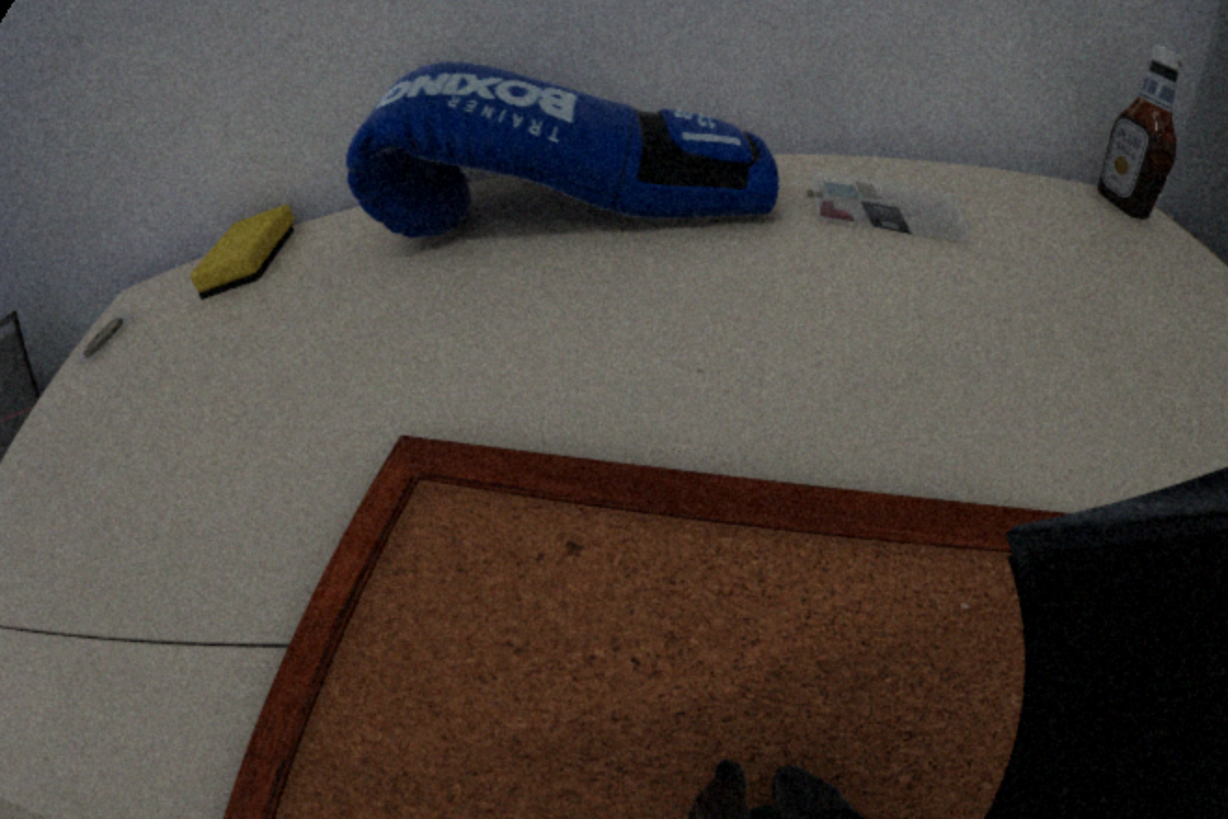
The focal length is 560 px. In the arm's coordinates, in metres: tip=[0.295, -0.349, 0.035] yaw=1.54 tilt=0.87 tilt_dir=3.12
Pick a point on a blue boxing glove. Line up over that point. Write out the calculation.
Blue boxing glove: at (514, 136)
Where the gripper would land: (745, 790)
Error right in the image ≈ -0.115 m
Error up in the image ≈ 0.295 m
Image right, in the arm's axes = (cos(yaw), sin(yaw)) = (cos(1.54), sin(1.54)) = (0.031, 1.000)
Image up, in the arm's axes = (-sin(yaw), cos(yaw)) = (-1.000, 0.031)
Move = error right · image right + error up · image up = -0.115 · (0.031, 1.000) + 0.295 · (-1.000, 0.031) = (-0.299, -0.106) m
Goal = tip + move = (0.295, -0.349) + (-0.299, -0.106) = (-0.004, -0.455) m
Length of the move = √((-0.299)² + (-0.106)²) = 0.317 m
Already lined up (within 0.02 m)? 0.317 ≥ 0.02, so no
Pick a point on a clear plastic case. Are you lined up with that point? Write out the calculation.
Clear plastic case: at (886, 201)
Where the gripper would land: (745, 790)
Error right in the image ≈ 0.124 m
Error up in the image ≈ 0.354 m
Image right, in the arm's axes = (cos(yaw), sin(yaw)) = (cos(1.54), sin(1.54)) = (0.031, 1.000)
Image up, in the arm's axes = (-sin(yaw), cos(yaw)) = (-1.000, 0.031)
Move = error right · image right + error up · image up = 0.124 · (0.031, 1.000) + 0.354 · (-1.000, 0.031) = (-0.350, 0.135) m
Goal = tip + move = (0.295, -0.349) + (-0.350, 0.135) = (-0.055, -0.214) m
Length of the move = √((-0.350)² + 0.135²) = 0.375 m
Lined up (within 0.02 m)? 0.375 ≥ 0.02, so no
